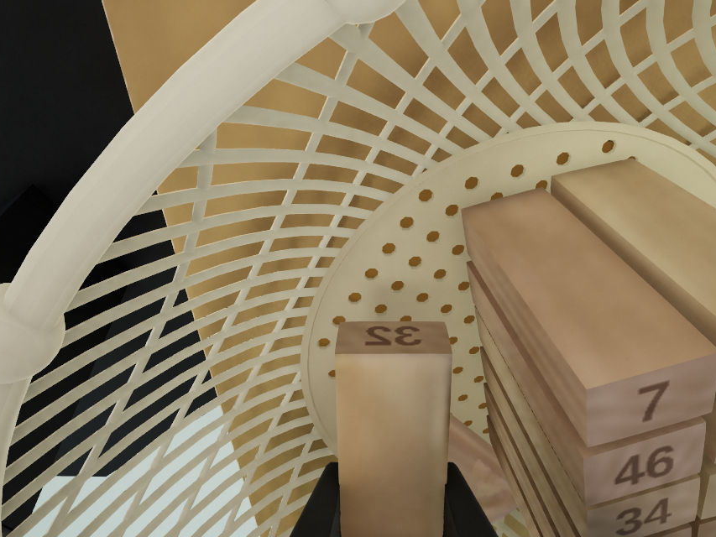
Query: Please compute the straight-line distance between the cream basket near (417, 262) and the wooden block near (577, 319). Round it.
Result: Roughly 0.06 m
Query: Assess if the spot at pixel (394, 436) is at a larger distance from the camera than the cream basket near (417, 262). True or false?
Result: False
Query: I'm trying to figure out if the spot at pixel (532, 402) or the spot at pixel (636, 474) is closer to the camera. Which?
Result: The spot at pixel (636, 474)
Query: What's the camera depth reading for the wooden block near (577, 319)? Round it.
Result: Roughly 0.09 m
Query: Work out how far the spot at pixel (541, 287) is from the camera's viewpoint. Round it.
Result: Roughly 0.10 m
Query: Check whether the distance from the camera to the spot at pixel (598, 303) exceeds 0.2 m. True or false?
Result: False
Query: distance the spot at pixel (579, 346) and the spot at pixel (598, 303)
Round it.
Result: Roughly 0.01 m
